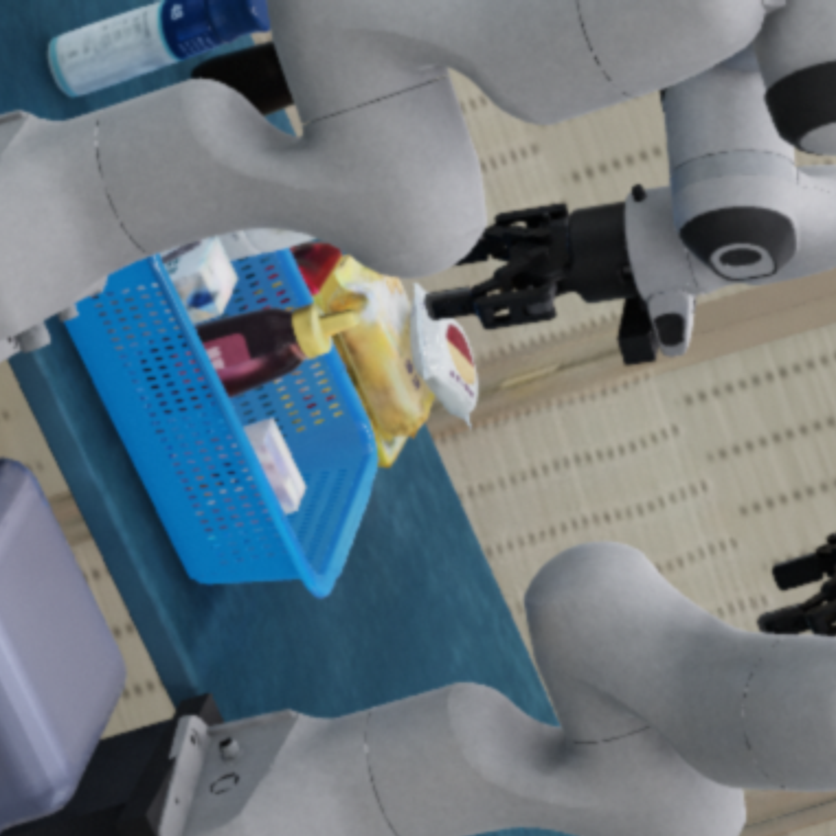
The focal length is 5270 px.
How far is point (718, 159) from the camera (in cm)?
396.6
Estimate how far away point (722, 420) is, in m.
5.078
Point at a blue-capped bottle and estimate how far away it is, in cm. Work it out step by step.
Location: (174, 25)
Opposite edges: (50, 71), (206, 19)
Apparent size = √((206 − 50)² + (71 − 19)²) = 164 px
Physical size ≈ 13.4 cm
Depth = focal length × physical size / apparent size = 5270 × 13.4 / 164 = 430.6 cm
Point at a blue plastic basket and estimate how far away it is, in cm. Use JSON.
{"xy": [334, 457], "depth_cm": 423.0}
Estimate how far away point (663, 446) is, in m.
5.100
